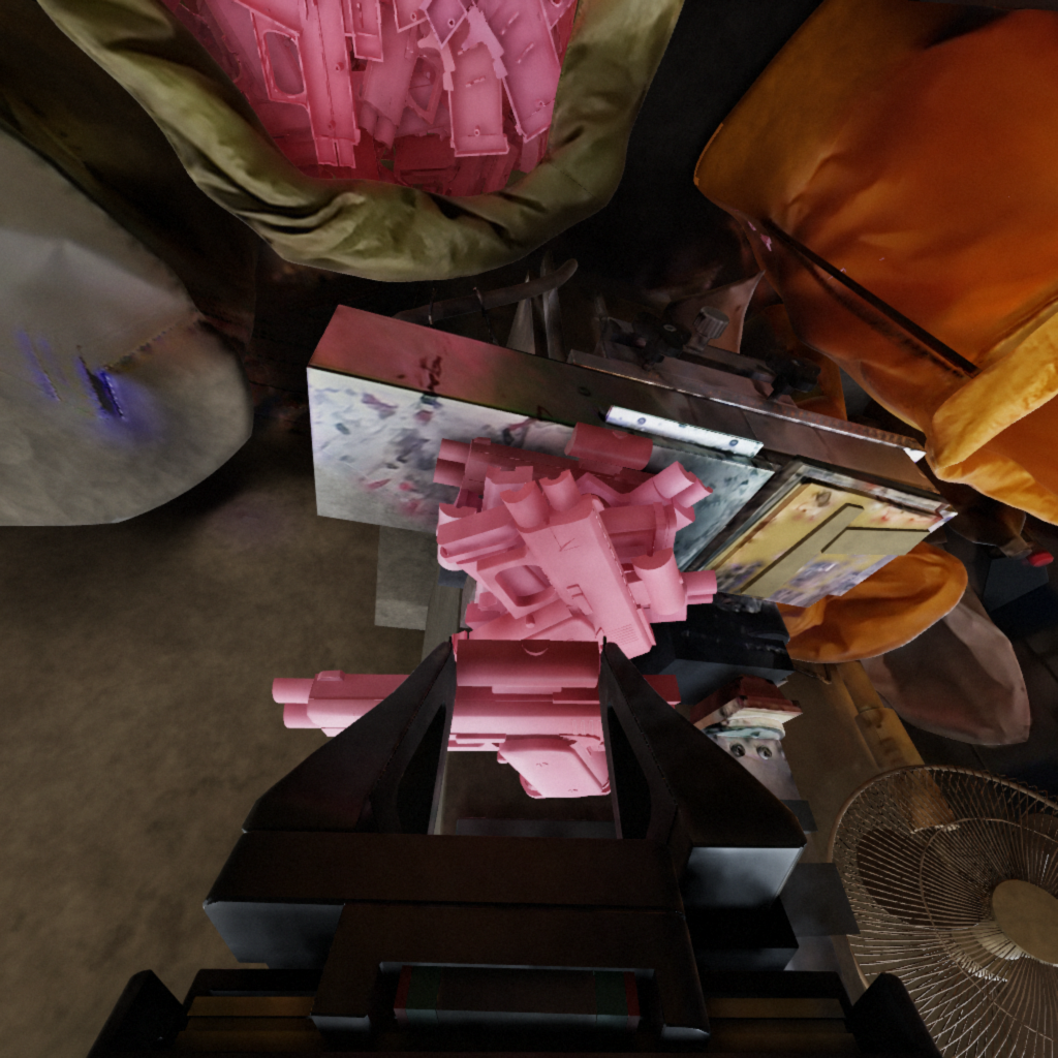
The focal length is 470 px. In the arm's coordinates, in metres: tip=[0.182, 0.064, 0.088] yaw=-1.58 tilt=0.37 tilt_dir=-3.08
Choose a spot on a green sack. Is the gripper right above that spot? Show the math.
Green sack: at (595, 148)
Going straight down, the gripper lands at: (523, 513)
Gap right in the picture ≈ 0.059 m
Gap up in the picture ≈ 0.057 m
Picture right, in the arm's axes = (cos(yaw), sin(yaw)) = (cos(-1.58), sin(-1.58)) = (-0.009, -1.000)
Picture up, in the arm's axes = (-sin(yaw), cos(yaw)) = (1.000, -0.009)
Move = gap right × picture right + gap up × picture up = 0.059 × (-0.009, -1.000) + 0.057 × (1.000, -0.009) = (0.056, -0.060) m
New position = tip + move = (0.182, 0.064) + (0.056, -0.060) = (0.238, 0.004) m
Length of the move = √(0.056² + (-0.060)²) = 0.082 m
Lined up (within 0.02 m)? 0.082 ≥ 0.02, so no
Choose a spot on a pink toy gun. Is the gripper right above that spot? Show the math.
Pink toy gun: at (664, 489)
Going straight down, the gripper lands at: (523, 513)
Gap right in the picture ≈ 0.074 m
Gap up in the picture ≈ -0.034 m, after correcting for the viewing angle (in raw pixels, the point is above the landing spot)
Picture right, in the arm's axes = (cos(yaw), sin(yaw)) = (cos(-1.58), sin(-1.58)) = (-0.009, -1.000)
Picture up, in the arm's axes = (-sin(yaw), cos(yaw)) = (1.000, -0.009)
Move = gap right × picture right + gap up × picture up = 0.074 × (-0.009, -1.000) + (-0.034) × (1.000, -0.009) = (-0.035, -0.074) m
New position = tip + move = (0.182, 0.064) + (-0.035, -0.074) = (0.147, -0.010) m
Length of the move = √((-0.035)² + (-0.074)²) = 0.082 m
Lined up (within 0.02 m)? 0.082 ≥ 0.02, so no
